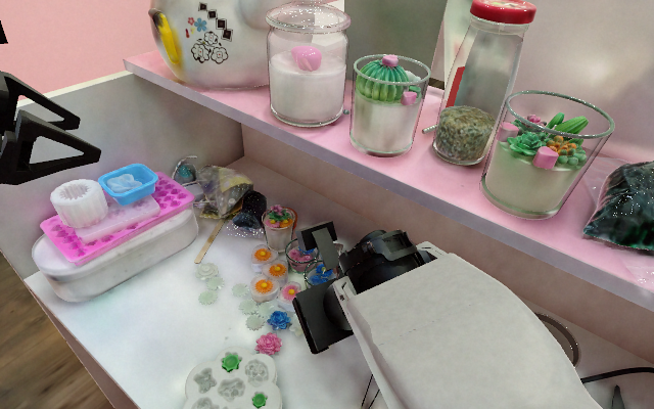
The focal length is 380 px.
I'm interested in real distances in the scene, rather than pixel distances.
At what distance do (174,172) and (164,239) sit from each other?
0.166m

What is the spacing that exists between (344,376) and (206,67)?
0.452m

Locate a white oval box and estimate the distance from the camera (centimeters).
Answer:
[153,252], 62.5 centimeters

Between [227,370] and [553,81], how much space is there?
1.736 feet

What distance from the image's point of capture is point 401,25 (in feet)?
1.617

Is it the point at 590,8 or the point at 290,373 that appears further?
the point at 290,373

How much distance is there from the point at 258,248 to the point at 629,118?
539 millimetres

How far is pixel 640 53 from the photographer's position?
0.372m

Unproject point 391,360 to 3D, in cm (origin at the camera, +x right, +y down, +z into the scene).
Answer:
(3.5, 8.4, 20.5)

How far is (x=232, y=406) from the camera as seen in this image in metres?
0.455

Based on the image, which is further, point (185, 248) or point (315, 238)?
point (185, 248)

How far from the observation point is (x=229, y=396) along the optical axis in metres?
0.469

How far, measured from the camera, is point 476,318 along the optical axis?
212 millimetres

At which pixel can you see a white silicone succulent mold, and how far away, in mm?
[229,387], 479 mm

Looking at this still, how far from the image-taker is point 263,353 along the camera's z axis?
20.71 inches

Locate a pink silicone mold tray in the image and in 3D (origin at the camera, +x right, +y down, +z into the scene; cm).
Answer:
(181, 197), at (-25.3, -1.2, 66.2)

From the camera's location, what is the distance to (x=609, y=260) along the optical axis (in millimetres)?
319

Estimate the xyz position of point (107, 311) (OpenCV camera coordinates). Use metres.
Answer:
(-0.329, 0.160, 0.572)

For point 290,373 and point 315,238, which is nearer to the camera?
point 315,238

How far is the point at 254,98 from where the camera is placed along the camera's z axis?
522mm
